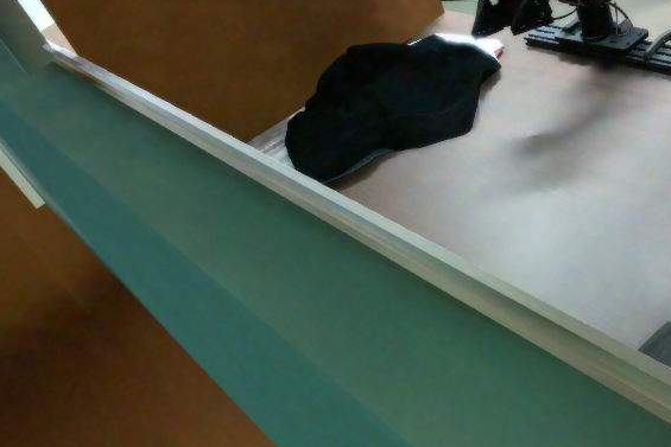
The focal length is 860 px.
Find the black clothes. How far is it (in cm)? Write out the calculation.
Pixel: (422, 90)
Opposite edges: (286, 133), (495, 59)
Size in pixels = √((495 − 286)² + (133 − 59)²) = 222 px
True size ≈ 45.9 cm
Depth = focal length × true size / size in pixels = 860 × 45.9 / 222 = 177.8 cm
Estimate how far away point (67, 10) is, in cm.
158.8
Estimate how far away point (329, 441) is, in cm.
109.2
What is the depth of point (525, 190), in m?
1.45
